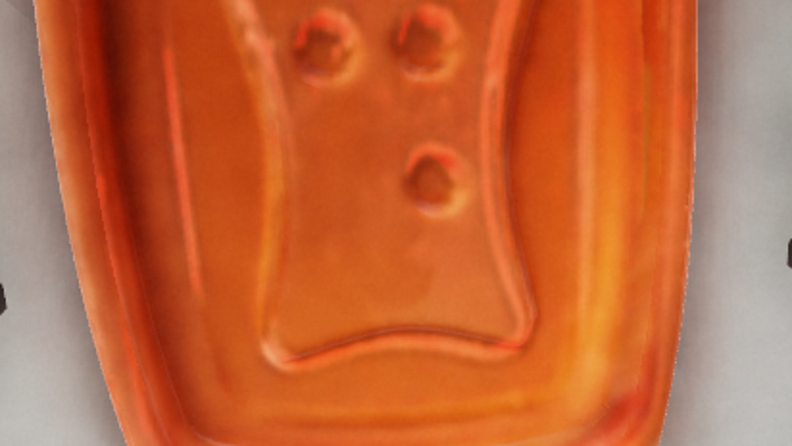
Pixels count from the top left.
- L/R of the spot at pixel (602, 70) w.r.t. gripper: Right.
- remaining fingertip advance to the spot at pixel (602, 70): 0.8 centimetres.
